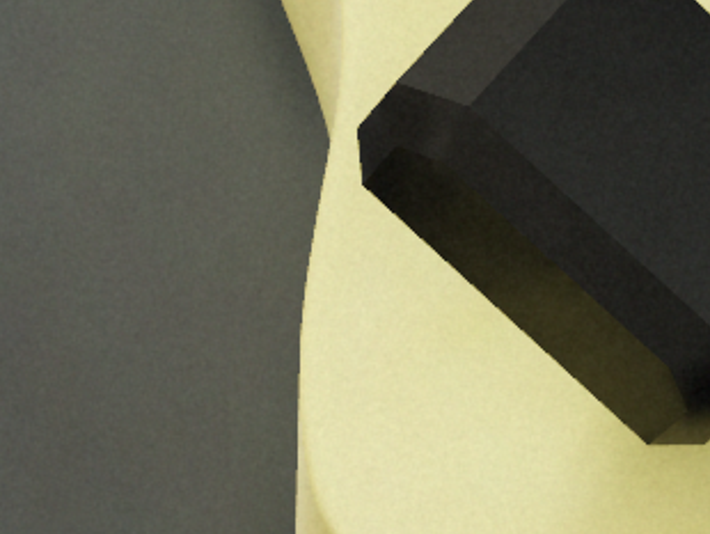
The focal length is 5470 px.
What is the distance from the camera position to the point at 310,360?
764mm

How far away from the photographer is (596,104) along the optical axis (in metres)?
0.696

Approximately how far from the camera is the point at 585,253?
69.2 centimetres

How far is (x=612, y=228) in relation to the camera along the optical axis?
691mm

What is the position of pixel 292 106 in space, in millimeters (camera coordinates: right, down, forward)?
(-10, -25, 862)

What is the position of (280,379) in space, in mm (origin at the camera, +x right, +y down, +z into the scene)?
(-11, 17, 836)

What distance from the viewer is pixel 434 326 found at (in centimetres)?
76.7

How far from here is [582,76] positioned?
0.696 m

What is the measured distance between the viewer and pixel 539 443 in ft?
2.486

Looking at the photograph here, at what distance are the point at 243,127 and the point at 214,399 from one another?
0.161 ft

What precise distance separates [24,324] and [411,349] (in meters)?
0.095

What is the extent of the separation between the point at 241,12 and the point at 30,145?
4.1cm

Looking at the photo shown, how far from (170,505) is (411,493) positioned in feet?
0.263

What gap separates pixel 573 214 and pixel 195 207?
169mm

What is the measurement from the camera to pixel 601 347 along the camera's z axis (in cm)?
70.2

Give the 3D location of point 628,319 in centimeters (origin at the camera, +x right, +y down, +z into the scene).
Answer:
(3.5, 0.7, 69.3)

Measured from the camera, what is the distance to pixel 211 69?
86.5 centimetres
